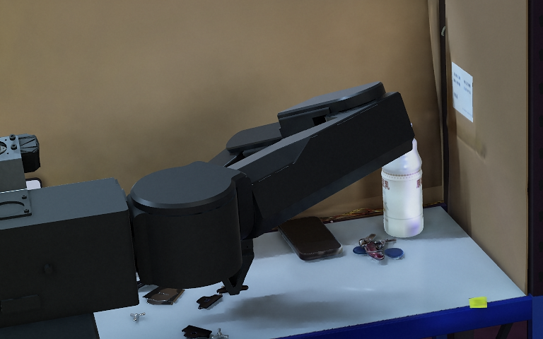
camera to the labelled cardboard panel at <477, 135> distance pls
2.18 m
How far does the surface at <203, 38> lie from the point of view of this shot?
2.22 m
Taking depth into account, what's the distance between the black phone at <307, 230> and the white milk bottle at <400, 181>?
0.19 m
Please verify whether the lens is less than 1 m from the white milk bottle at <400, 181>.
no
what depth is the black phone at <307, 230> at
2.31 m
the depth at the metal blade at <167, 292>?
2.14 m
